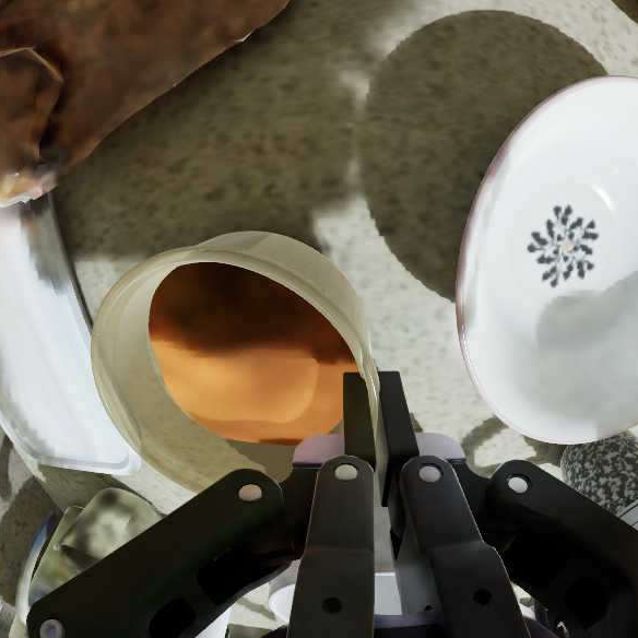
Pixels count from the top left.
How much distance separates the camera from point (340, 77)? About 13.0 cm.
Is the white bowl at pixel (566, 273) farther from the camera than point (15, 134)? Yes.
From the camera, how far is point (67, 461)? About 23.3 cm.
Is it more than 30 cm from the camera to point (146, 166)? No.
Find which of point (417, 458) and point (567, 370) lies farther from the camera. Point (567, 370).
